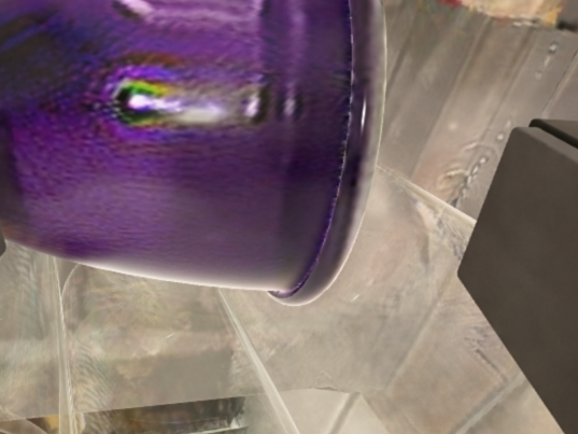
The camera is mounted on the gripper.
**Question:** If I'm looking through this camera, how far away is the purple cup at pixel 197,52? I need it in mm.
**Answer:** 71 mm.

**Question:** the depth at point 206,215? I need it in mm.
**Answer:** 78 mm.

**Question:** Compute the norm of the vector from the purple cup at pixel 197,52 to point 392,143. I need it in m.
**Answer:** 0.142 m.

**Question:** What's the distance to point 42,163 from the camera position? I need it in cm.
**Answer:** 7.0 cm.

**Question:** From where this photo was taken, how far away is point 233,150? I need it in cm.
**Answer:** 7.3 cm.

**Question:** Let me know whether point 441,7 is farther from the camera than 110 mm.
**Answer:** Yes.

